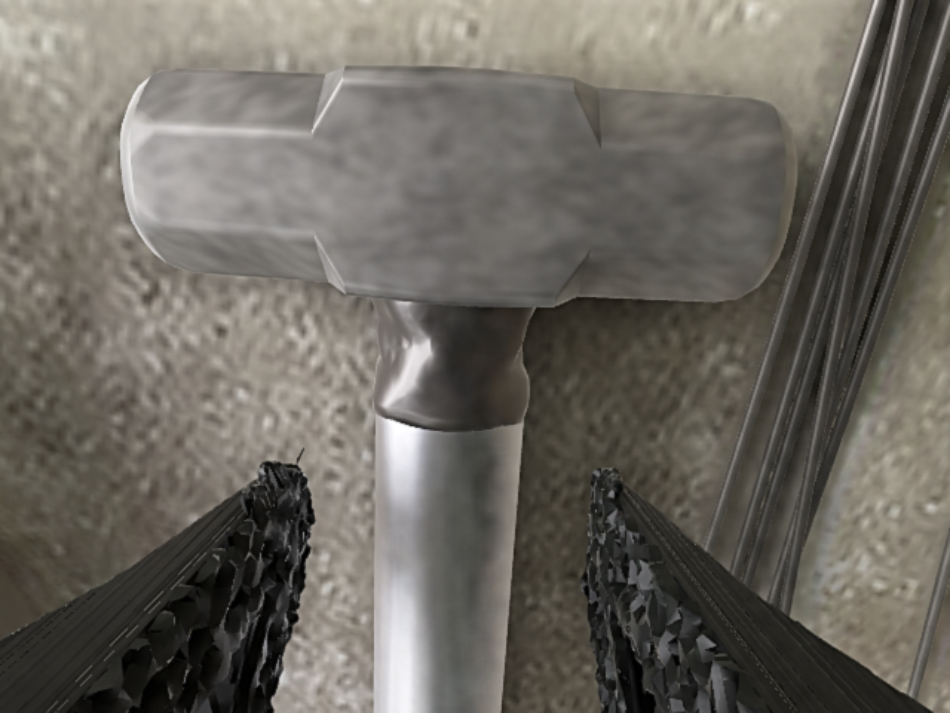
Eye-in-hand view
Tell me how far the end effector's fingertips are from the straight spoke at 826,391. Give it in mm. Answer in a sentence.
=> The straight spoke at 826,391 lies roughly 67 mm from the fingertips.
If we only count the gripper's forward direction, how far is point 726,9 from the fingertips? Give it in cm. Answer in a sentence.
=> Only counting the approach direction, point 726,9 is forward of the fingertip plane by 4.0 cm.
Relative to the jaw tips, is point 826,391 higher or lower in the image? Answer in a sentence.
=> Point 826,391 is higher in the image.
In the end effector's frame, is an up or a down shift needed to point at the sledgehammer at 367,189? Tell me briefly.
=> It's up.
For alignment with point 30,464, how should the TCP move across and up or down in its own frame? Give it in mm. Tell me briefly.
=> Go 81 mm to the left and 12 mm down.
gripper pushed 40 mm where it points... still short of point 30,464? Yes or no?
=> No
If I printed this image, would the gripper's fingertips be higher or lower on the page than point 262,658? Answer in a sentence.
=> The gripper's fingertips are higher in the image.
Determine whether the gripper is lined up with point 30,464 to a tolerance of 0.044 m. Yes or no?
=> No
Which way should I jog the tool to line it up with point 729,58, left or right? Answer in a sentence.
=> For alignment with point 729,58, the direction of travel is right.
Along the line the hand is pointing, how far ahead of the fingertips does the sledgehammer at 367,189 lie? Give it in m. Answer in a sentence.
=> The approach depth from the fingertips to the sledgehammer at 367,189 is about 0.006 m.
